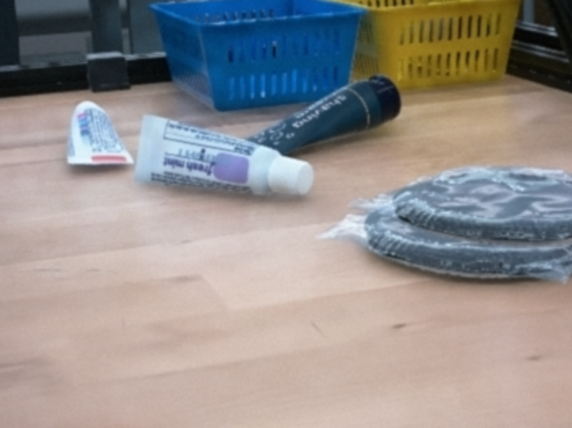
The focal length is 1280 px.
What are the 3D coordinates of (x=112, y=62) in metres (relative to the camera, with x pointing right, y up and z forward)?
(-0.126, 0.110, 0.933)

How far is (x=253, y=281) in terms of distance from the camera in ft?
1.59

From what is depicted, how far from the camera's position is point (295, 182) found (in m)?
0.59

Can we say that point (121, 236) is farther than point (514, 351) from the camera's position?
Yes

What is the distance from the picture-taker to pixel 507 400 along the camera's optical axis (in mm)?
367

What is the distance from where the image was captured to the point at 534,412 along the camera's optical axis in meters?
0.36

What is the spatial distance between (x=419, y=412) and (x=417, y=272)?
12.8cm

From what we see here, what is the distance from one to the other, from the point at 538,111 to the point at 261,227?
0.28m

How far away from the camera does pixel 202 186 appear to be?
62.2 cm

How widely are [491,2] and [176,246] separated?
0.39 m

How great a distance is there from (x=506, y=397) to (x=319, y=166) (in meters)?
0.31

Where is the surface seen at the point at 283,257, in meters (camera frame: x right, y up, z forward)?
(-0.001, -0.017, 0.512)

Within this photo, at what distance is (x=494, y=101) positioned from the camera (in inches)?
31.95

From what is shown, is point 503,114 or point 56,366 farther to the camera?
point 503,114

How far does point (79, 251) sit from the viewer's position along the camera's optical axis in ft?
1.75

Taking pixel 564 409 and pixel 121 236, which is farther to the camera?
pixel 121 236

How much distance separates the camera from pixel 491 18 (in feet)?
2.80
